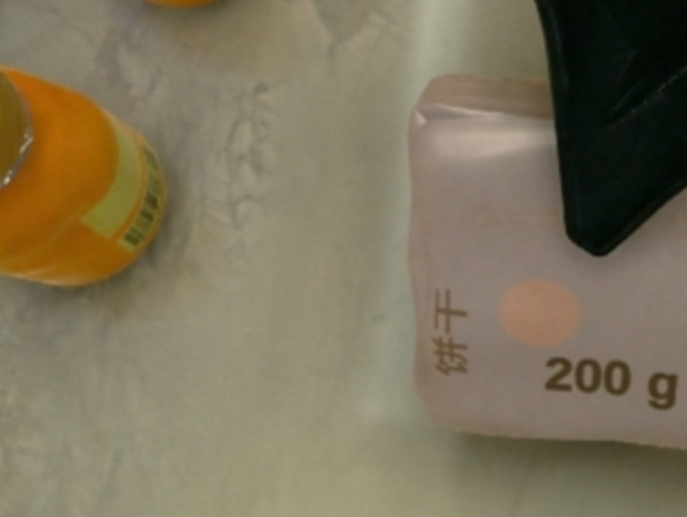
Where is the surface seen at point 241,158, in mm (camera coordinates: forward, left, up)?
(463, 36, 36)

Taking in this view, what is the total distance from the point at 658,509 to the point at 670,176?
15.2cm

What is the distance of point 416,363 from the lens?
373mm

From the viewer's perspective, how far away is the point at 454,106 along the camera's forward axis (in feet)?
1.060

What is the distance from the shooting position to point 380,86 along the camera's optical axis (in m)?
0.460

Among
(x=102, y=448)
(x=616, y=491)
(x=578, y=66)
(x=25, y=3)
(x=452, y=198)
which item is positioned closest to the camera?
(x=578, y=66)

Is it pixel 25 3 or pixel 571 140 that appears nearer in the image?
pixel 571 140

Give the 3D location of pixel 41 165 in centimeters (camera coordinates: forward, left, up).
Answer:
(37.8, 8.7, 2.7)

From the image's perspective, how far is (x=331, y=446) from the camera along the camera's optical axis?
43.9 centimetres

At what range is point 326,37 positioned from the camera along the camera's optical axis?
46.6cm

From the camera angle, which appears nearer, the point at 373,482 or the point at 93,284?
the point at 373,482

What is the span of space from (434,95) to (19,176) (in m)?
0.127

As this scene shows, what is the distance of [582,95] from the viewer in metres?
0.303

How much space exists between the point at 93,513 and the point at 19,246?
108 mm

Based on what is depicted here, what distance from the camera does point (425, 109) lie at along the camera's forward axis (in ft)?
1.070

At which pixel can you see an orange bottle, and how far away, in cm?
(111, 178), 40.3 cm

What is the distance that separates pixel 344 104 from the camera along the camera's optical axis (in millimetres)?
460

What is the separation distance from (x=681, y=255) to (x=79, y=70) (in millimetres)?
248
